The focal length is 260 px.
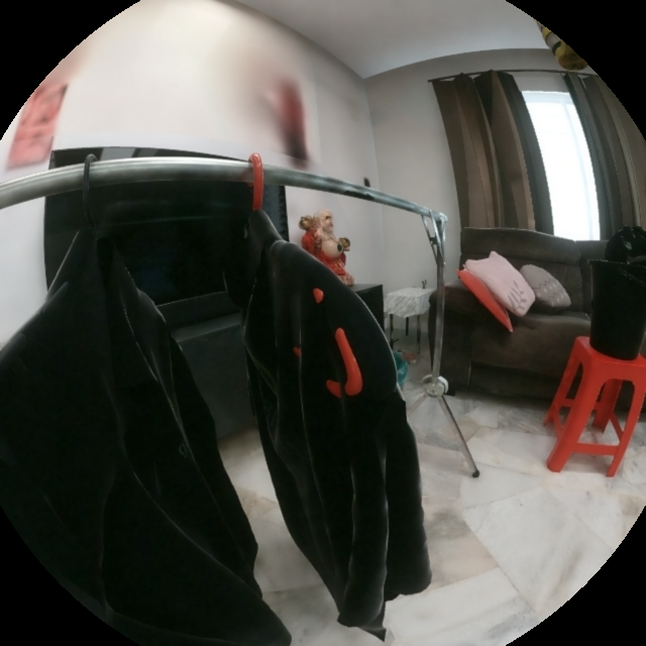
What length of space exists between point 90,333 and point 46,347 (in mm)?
56

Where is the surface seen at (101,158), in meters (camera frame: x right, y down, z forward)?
(-0.745, -0.552, 0.497)

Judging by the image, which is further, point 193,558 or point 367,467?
point 193,558

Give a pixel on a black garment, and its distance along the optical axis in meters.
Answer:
[364, 513], 0.088 meters

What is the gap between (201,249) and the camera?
88.7cm

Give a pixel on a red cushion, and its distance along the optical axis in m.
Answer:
(501, 310), 0.933 m

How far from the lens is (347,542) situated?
127 mm

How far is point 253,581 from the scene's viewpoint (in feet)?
0.961

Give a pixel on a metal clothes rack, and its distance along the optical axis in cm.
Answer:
(275, 177), 24.2 cm

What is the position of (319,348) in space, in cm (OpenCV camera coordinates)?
(-0.2, 1.1, 11.3)

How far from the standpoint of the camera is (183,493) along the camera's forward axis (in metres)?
0.229

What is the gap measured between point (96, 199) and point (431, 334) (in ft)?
4.980

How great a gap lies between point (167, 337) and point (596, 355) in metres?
1.116

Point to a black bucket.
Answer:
[607,338]

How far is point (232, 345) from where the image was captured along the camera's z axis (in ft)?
2.422

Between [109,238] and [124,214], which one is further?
[124,214]

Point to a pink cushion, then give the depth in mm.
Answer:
(510,286), 955 mm

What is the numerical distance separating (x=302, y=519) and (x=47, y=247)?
1013 millimetres

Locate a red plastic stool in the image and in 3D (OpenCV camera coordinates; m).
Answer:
(608,370), at (0.900, 0.151, 0.429)

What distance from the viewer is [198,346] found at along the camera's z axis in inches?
25.59

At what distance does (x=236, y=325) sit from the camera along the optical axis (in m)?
0.740

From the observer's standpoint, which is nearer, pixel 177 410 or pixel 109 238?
pixel 109 238

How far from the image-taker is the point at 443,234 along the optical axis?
0.615 metres
